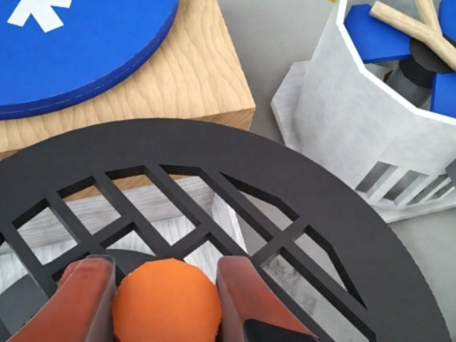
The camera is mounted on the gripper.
how much further does the gripper need to advance to be level with the forked twig at 433,33
about 6.2 inches
What forward distance along the gripper's pointing direction separates the fingertips from the cover at 31,111?
about 3.1 inches
Move the jaws to point at the forked twig at 433,33: how far each way?
right: 5.6 inches, up: 1.7 inches
For alignment with the cover at 31,111, is a left correction of the hand required? True or false?
true
In this camera frame, is the cover at 31,111 above or below where the gripper is pointing, i.e. should it move up or down?
up
